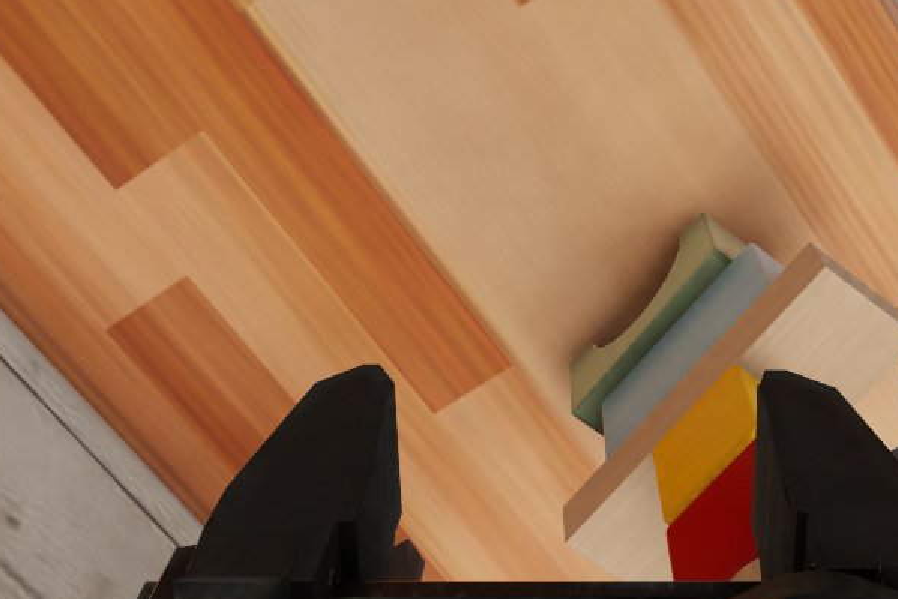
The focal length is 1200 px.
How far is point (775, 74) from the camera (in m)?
0.322
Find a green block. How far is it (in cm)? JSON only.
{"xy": [708, 239], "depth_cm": 31.5}
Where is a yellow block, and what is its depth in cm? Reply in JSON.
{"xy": [726, 427], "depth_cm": 25.0}
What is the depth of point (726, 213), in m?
0.334
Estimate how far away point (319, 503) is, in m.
0.142
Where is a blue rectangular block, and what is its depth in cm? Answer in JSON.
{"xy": [730, 304], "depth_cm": 28.9}
